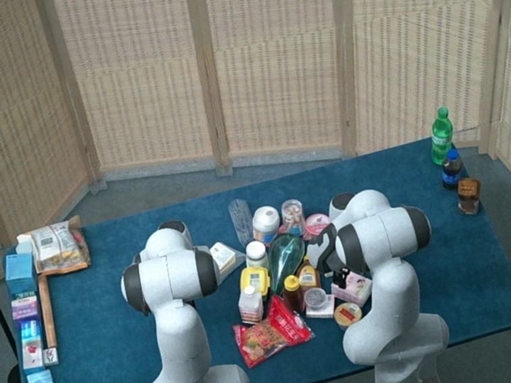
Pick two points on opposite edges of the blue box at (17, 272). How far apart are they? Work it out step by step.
Real span: about 9.3 cm
Endpoints: (6, 274), (37, 271)
Apparent span = sqrt((37 - 6)^2 + (274 - 271)^2) = 31 px
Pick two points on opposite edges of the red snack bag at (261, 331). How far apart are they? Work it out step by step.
Real span: about 18.5 cm
Endpoints: (237, 343), (298, 314)
Apparent span = sqrt((298 - 237)^2 + (343 - 314)^2) = 68 px
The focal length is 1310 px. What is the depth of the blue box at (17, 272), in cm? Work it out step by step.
Distance from the camera = focal length * real span / apparent span = 1310 * 9.3 / 31 = 393.0 cm
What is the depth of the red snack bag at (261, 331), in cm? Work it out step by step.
Distance from the camera = focal length * real span / apparent span = 1310 * 18.5 / 68 = 356.4 cm
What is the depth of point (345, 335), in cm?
316.3
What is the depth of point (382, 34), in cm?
444.3
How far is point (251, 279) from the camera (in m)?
3.667
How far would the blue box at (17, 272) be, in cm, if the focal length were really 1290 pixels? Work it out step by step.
Distance from the camera = focal length * real span / apparent span = 1290 * 9.3 / 31 = 387.0 cm
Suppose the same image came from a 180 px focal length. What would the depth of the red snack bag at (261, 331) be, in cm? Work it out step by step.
Distance from the camera = focal length * real span / apparent span = 180 * 18.5 / 68 = 49.0 cm
